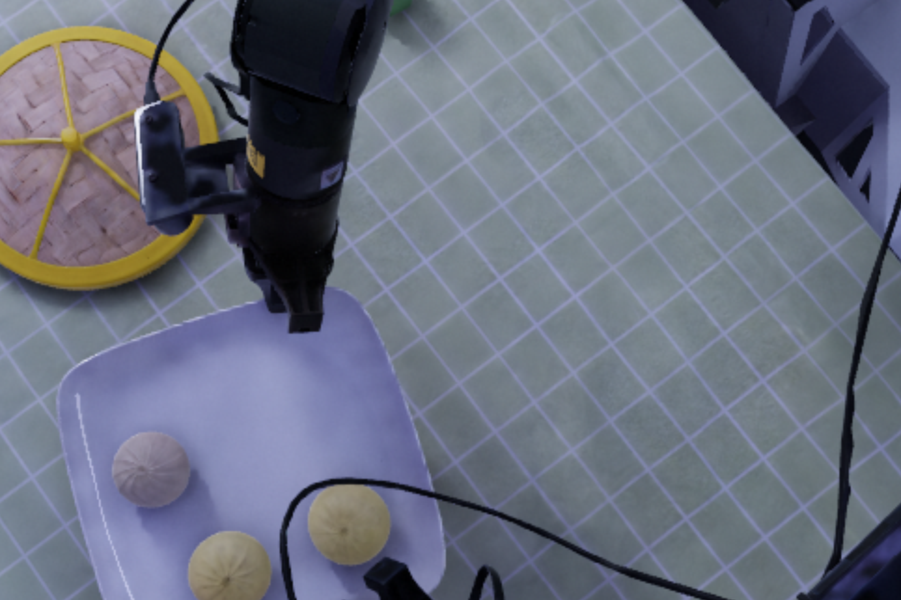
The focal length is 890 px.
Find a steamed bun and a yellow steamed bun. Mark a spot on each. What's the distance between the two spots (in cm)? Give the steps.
Steamed bun: at (153, 474), depth ≈ 58.7 cm
Yellow steamed bun: at (346, 539), depth ≈ 58.1 cm
Gap in the image plane ≈ 13.3 cm
Depth gap = 58.7 − 58.1 = 0.6 cm
Distance = √(gap in the image plane² + depth gap²) = √(13.3² + 0.6²) = 13.3 cm
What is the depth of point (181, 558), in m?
0.62
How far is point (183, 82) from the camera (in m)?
0.73
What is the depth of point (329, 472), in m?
0.62
